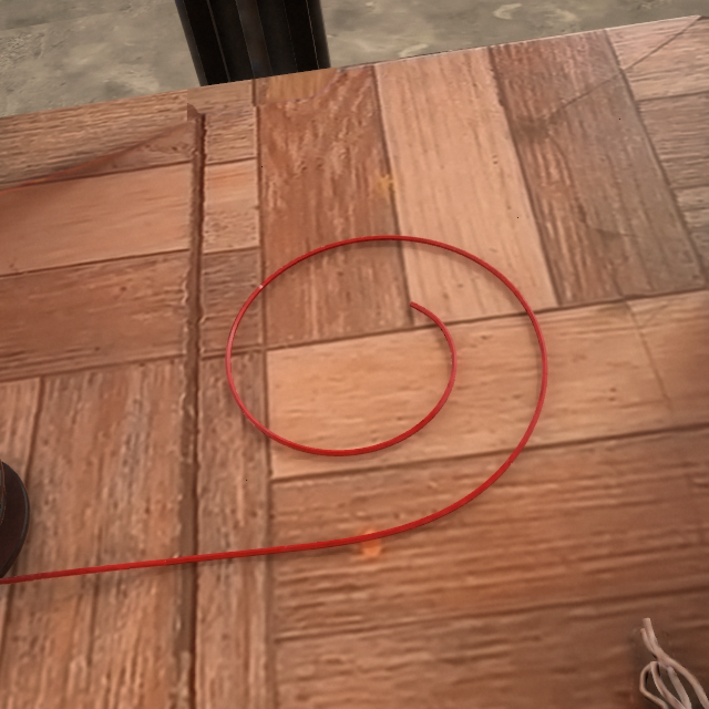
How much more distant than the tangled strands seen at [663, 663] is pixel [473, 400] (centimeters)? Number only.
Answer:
6.0
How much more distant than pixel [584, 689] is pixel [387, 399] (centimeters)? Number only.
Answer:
6.1
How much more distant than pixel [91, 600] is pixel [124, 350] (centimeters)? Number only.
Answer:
5.5
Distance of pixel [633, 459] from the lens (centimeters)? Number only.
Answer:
27.8
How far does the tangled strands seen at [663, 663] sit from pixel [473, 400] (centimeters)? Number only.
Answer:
9.6
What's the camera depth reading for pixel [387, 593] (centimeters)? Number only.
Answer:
26.2
